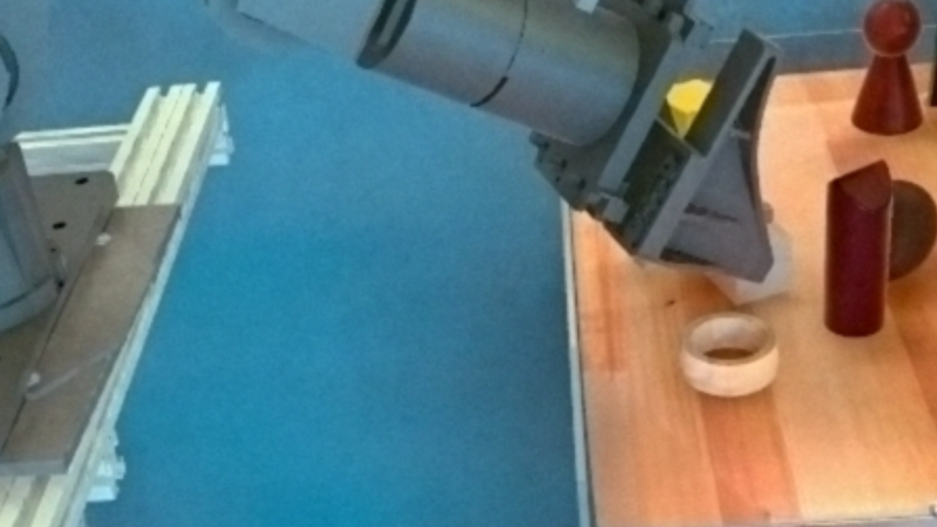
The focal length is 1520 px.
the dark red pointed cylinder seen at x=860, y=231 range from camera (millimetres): 634
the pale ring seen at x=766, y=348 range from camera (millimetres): 637
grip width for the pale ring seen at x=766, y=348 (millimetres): 40
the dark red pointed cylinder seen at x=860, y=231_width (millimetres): 26
